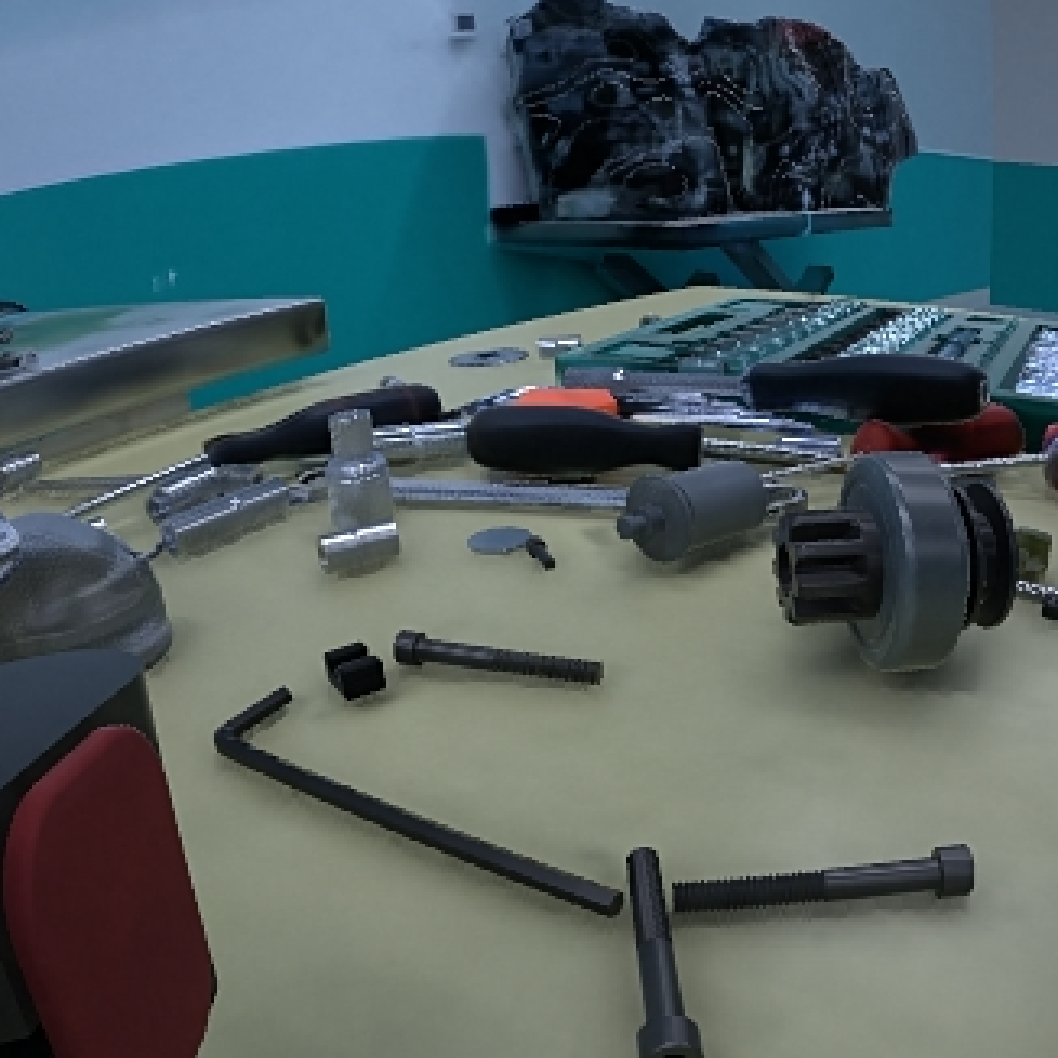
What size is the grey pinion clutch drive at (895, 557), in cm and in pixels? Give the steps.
Actual size: about 5.3 cm
Edges: (798, 509), (1008, 614)
Apparent size = sqrt((1008 - 798)^2 + (614 - 509)^2) = 235 px
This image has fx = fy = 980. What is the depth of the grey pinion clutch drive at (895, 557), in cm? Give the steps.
Depth = focal length * actual size / apparent size = 980 * 5.3 / 235 = 22.1 cm
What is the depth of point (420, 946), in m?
0.150
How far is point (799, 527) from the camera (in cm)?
20.6
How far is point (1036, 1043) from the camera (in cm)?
12.4
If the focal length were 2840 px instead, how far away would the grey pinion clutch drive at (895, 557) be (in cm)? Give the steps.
Depth = focal length * actual size / apparent size = 2840 * 5.3 / 235 = 64.1 cm
